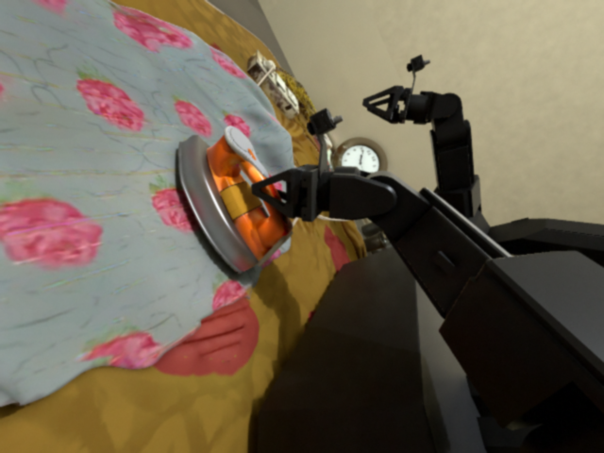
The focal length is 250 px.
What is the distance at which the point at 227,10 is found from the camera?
848 millimetres

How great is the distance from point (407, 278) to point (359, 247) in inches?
19.03

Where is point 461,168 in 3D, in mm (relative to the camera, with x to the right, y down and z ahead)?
(377, -137, 590)

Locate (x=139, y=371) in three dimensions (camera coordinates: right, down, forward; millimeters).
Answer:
(-169, 150, 259)

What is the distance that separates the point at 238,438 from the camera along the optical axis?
318 mm

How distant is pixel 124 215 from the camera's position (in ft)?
0.991

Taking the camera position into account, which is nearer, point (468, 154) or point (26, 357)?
point (26, 357)

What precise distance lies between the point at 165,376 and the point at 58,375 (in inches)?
3.74

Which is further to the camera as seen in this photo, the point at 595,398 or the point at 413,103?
the point at 413,103

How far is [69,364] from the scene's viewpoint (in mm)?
217

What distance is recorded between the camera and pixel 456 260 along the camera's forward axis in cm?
23.6

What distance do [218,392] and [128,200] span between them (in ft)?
0.880

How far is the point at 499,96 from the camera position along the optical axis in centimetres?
97.5

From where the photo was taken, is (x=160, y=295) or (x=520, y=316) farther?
(x=160, y=295)

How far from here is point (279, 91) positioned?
82.6 cm

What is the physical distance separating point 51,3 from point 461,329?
0.607 metres

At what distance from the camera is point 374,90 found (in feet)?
3.708
